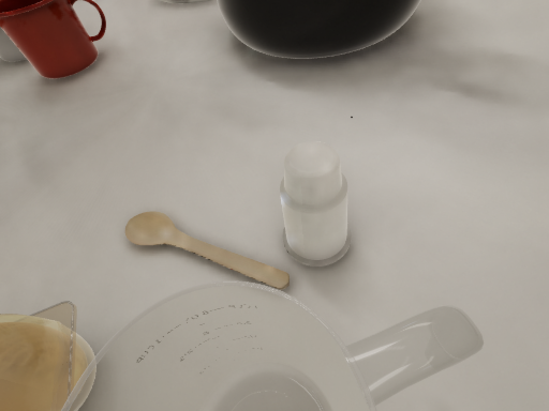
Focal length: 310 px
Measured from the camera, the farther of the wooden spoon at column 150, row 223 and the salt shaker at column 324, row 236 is the wooden spoon.
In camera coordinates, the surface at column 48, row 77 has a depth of 39.5 centimetres.
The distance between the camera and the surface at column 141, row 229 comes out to 22.2 centimetres.
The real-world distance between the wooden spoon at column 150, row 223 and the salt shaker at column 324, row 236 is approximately 13.0 centimetres.
